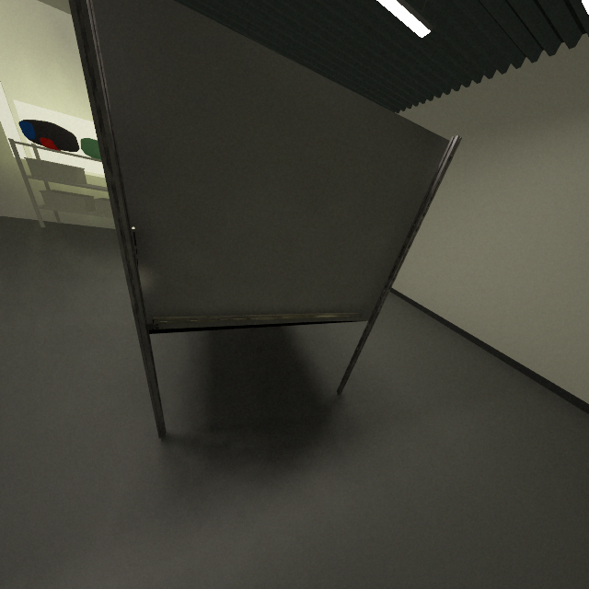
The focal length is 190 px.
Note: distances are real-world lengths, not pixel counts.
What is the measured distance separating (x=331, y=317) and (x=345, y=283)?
240 millimetres

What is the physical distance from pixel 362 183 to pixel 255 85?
509 mm

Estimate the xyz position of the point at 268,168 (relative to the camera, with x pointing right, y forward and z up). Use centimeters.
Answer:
(-9.6, 69.4, 46.1)

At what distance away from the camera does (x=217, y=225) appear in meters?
0.729

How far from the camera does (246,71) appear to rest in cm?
56.3

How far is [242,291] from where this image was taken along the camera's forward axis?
891 millimetres

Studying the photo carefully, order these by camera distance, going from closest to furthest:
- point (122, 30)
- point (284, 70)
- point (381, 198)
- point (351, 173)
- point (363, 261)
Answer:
point (122, 30), point (284, 70), point (351, 173), point (381, 198), point (363, 261)

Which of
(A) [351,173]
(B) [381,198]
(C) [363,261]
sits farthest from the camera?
(C) [363,261]

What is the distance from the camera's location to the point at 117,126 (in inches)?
21.06

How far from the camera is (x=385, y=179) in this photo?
848mm

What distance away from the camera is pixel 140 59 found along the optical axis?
19.48 inches

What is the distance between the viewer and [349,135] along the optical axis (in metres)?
0.724

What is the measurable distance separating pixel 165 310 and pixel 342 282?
87.7cm

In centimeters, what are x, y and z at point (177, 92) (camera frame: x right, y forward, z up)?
(-33.6, 54.1, 57.8)

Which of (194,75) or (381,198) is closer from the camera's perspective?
(194,75)

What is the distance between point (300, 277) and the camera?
95.9 cm

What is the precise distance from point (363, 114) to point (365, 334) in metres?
1.124

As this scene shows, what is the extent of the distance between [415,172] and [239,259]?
2.957 feet

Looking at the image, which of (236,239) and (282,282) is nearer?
(236,239)

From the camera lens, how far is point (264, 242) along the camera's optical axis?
0.816m

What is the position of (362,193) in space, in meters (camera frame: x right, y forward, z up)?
(0.304, 0.848, 0.452)

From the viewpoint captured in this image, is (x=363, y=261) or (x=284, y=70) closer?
(x=284, y=70)

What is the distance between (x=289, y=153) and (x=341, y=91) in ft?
0.862
